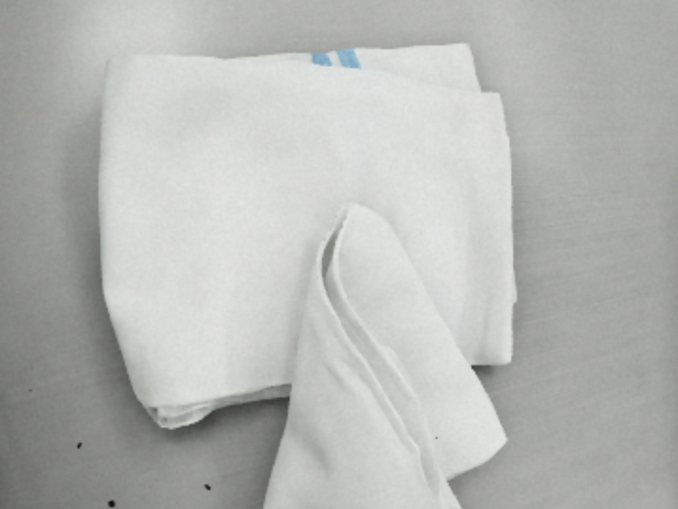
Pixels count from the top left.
Is the spot at pixel 650,279 out past 6.6 inches from the camera? True or false? true
Find the depth of the spot at pixel 608,167. I need it in inches. Its depth is about 12.1 inches.
What is the Euclidean distance between the spot at pixel 209,492 and the spot at pixel 472,163? I need it in inches. roughly 7.9 inches
Do you think the spot at pixel 50,112 or the spot at pixel 637,335 is closer to the camera? It's the spot at pixel 50,112.
From where this photo was taken, how far away is the spot at pixel 472,163? I need it in inches. It's roughly 10.2 inches from the lens.
Please tell me the depth of the spot at pixel 209,492 as seen from the camera. I need it in inches. Approximately 8.9 inches.
How far from the spot at pixel 50,112 is the spot at pixel 637,335? I need it in inches. Best guess: 13.8 inches.
The spot at pixel 184,473 — depth? I need it in inches. Somewhere near 8.8 inches.
